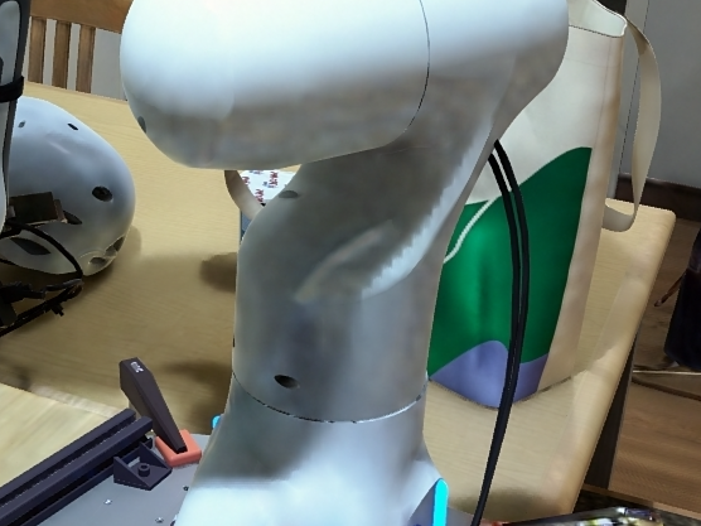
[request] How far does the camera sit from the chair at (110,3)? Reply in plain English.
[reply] Depth: 203.4 cm.
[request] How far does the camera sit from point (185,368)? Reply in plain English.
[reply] Depth: 121.0 cm.
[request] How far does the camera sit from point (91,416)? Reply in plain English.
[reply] Depth: 99.3 cm.
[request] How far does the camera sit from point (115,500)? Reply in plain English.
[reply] Depth: 88.4 cm.
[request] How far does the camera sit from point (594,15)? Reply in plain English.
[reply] Depth: 120.2 cm.
